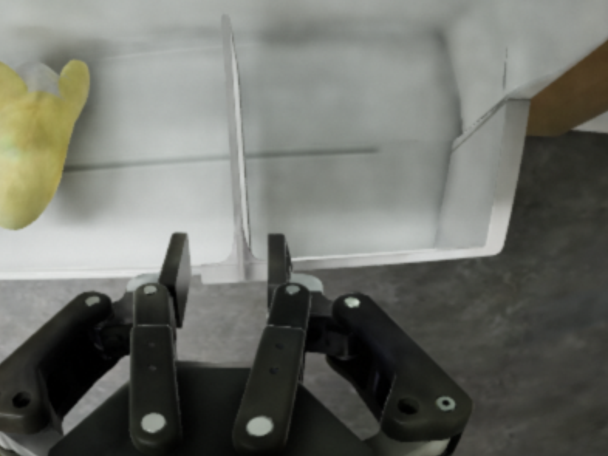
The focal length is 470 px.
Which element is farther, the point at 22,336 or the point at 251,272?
the point at 22,336

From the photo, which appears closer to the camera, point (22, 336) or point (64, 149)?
point (64, 149)

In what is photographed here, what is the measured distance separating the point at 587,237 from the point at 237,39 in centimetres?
131.3

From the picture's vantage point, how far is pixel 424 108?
1.079 feet

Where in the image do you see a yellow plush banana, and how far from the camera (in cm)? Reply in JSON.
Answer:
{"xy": [23, 193], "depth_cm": 24.6}

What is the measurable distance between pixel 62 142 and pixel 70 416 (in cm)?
111.5

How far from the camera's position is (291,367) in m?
0.117

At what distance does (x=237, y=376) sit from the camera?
12.1 centimetres

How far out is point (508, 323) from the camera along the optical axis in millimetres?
1216

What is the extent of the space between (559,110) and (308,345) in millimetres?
1023

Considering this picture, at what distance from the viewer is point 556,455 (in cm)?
119.6

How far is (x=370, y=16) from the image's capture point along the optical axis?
1.021 feet

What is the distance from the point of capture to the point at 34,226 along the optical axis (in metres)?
0.303

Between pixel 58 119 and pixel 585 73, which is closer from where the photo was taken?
pixel 58 119

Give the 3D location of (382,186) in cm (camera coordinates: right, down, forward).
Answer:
(5.5, -2.9, 32.4)

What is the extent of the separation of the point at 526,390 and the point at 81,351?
134.7 cm

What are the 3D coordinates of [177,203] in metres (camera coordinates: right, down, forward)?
(-0.086, -0.017, 0.312)

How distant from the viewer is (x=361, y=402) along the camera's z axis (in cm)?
116.9
